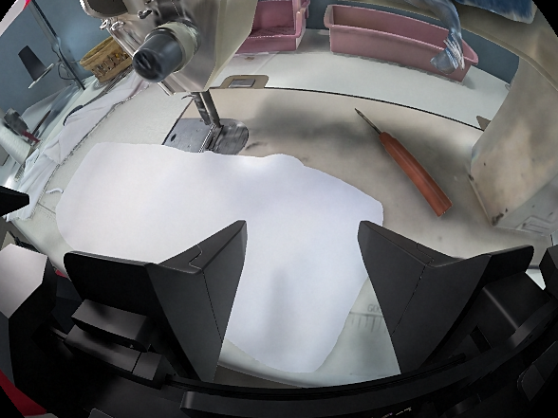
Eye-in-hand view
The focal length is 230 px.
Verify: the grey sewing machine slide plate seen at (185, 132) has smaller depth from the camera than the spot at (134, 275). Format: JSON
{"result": false}
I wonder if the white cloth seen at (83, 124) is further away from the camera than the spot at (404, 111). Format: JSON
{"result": true}
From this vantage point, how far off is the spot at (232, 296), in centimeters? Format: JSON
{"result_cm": 8.4}
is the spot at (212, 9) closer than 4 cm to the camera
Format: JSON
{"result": false}
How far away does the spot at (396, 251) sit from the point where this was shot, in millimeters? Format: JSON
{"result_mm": 74}
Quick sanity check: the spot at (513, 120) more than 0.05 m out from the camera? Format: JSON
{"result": true}
